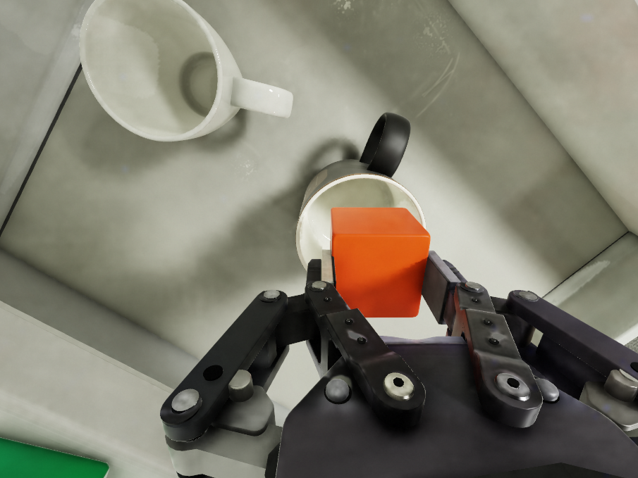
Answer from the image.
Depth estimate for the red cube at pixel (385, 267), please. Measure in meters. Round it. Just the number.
0.15
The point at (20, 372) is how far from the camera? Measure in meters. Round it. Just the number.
0.13
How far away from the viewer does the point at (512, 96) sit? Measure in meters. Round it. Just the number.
0.26
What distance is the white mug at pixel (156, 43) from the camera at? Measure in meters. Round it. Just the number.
0.20
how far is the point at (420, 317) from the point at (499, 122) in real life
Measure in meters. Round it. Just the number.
0.21
